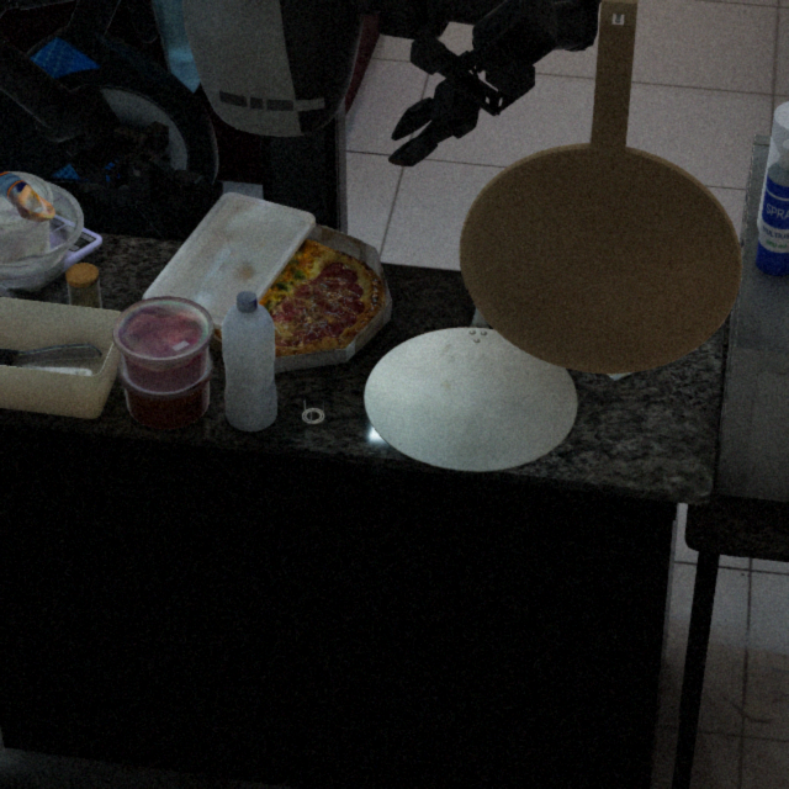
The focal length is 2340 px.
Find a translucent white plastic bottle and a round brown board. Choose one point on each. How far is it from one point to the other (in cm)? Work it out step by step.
Translucent white plastic bottle: at (254, 337), depth ≈ 359.1 cm
Round brown board: at (619, 245), depth ≈ 332.9 cm
Offset across the image ≈ 54.8 cm
Depth offset = 359.1 - 332.9 = 26.2 cm
Straight-line distance = √(offset across the image² + depth offset²) = √(54.8² + 26.2²) = 60.7 cm
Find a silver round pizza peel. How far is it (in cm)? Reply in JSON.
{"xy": [448, 414], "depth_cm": 374.7}
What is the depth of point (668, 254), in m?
3.324
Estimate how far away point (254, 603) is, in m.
3.947
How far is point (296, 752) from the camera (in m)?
4.187
